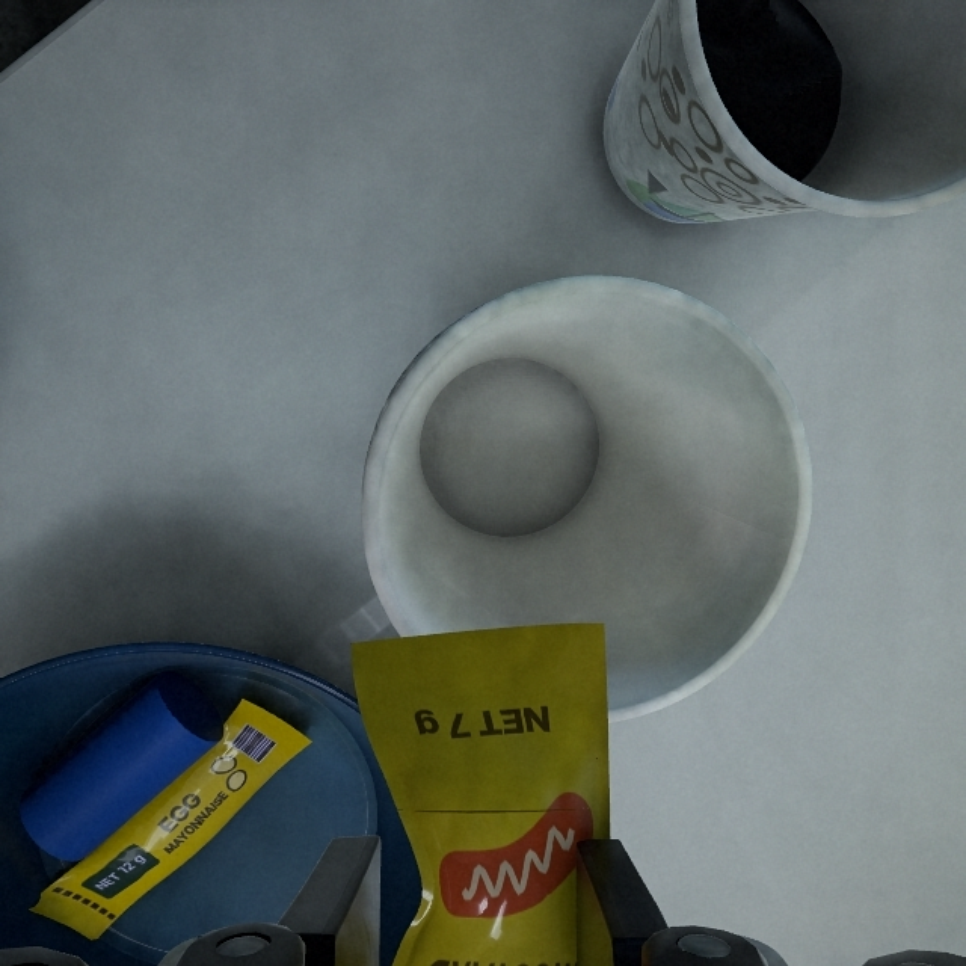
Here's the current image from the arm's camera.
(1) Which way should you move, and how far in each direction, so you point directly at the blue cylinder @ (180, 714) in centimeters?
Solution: 9.5 left; 0.6 up
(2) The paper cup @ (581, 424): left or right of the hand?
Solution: right
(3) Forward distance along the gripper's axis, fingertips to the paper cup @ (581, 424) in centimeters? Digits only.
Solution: 13.6
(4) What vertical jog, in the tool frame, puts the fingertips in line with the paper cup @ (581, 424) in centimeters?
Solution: 9.8 up
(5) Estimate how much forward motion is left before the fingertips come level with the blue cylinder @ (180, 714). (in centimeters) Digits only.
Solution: 14.1
